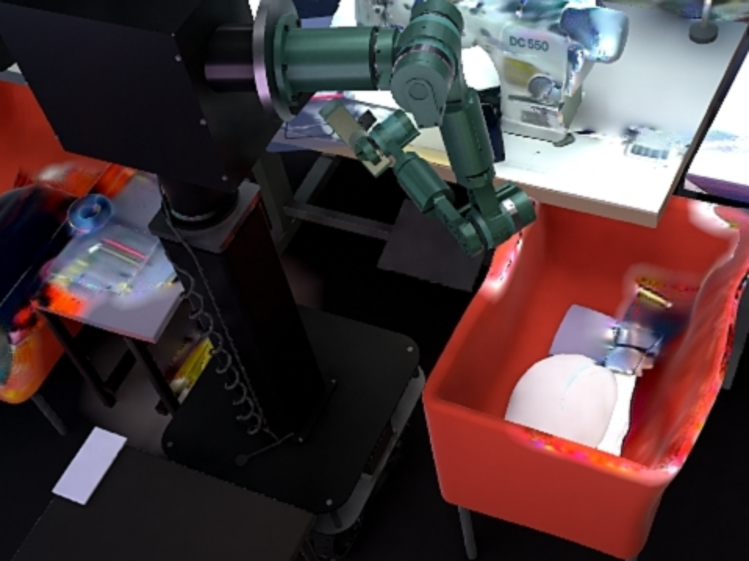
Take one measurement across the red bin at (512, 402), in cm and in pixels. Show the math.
True size ≈ 46.8 cm
Edge pixels: (459, 321), (704, 422)
Size in pixels = √((704 − 459)² + (422 − 321)²) = 265 px
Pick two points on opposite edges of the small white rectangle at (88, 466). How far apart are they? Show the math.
True size ≈ 16.6 cm
Edge pixels: (68, 498), (111, 432)
Size in pixels = √((111 − 68)² + (498 − 432)²) = 79 px
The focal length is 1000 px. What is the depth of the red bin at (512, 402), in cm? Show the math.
Distance = focal length × true size ÷ size in pixels = 1000 × 46.8 ÷ 265 = 176.6 cm
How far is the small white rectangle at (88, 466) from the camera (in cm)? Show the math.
Distance = focal length × true size ÷ size in pixels = 1000 × 16.6 ÷ 79 = 210.1 cm
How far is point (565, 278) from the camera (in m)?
2.116
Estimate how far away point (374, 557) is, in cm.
239.4
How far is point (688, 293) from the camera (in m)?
2.036
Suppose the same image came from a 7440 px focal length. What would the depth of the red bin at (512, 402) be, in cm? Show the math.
Distance = focal length × true size ÷ size in pixels = 7440 × 46.8 ÷ 265 = 1313.9 cm
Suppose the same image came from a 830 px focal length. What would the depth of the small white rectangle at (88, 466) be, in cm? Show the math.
Distance = focal length × true size ÷ size in pixels = 830 × 16.6 ÷ 79 = 174.4 cm
